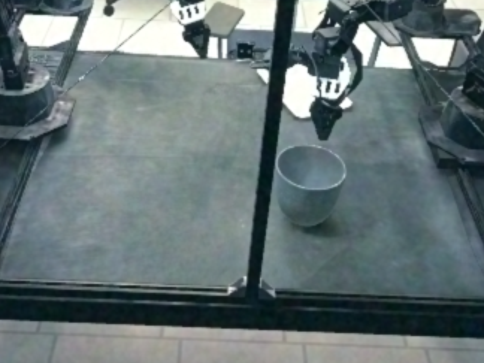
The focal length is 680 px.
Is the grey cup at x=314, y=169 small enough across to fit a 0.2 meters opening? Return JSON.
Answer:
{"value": true}
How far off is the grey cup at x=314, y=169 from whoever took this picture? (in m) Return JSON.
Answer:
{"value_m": 1.27}
